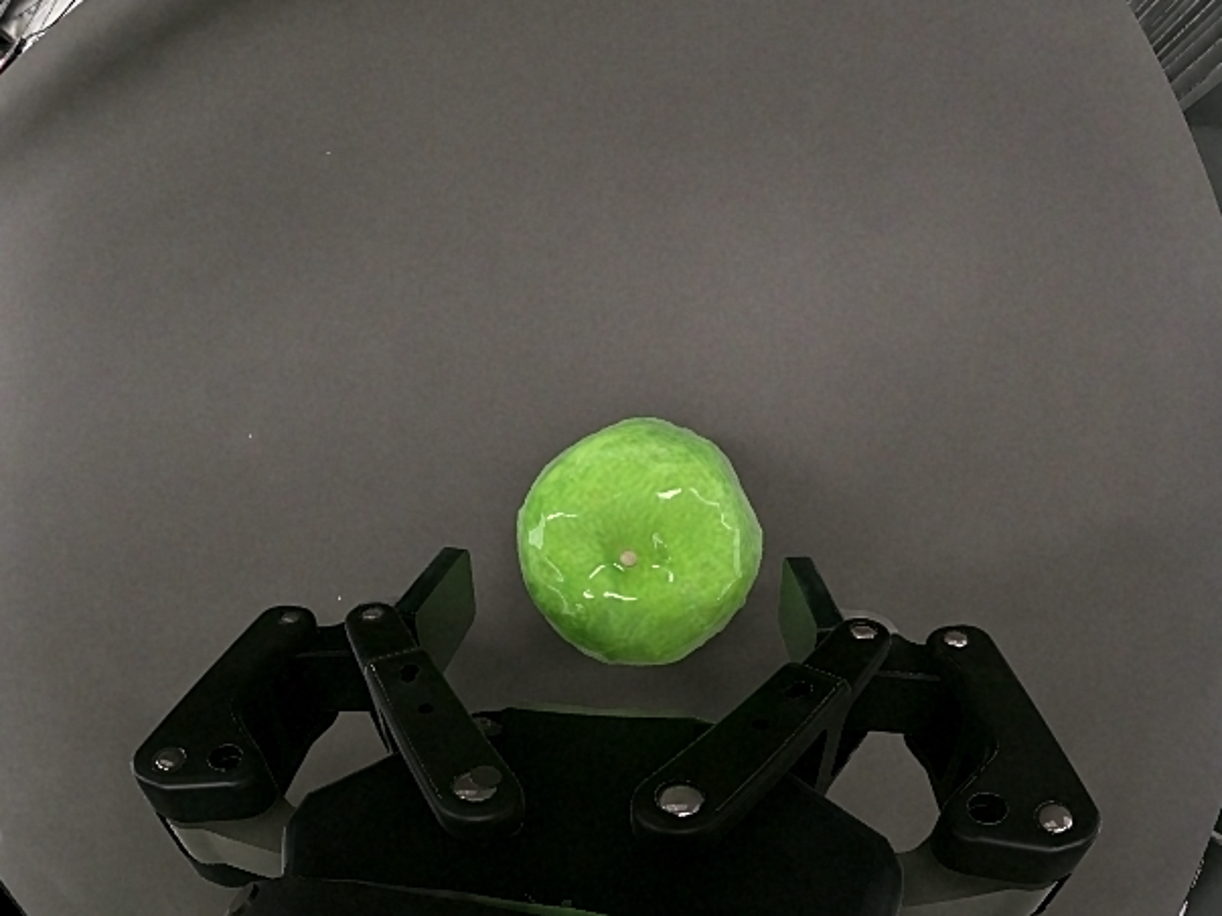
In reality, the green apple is 0.06 m wide.
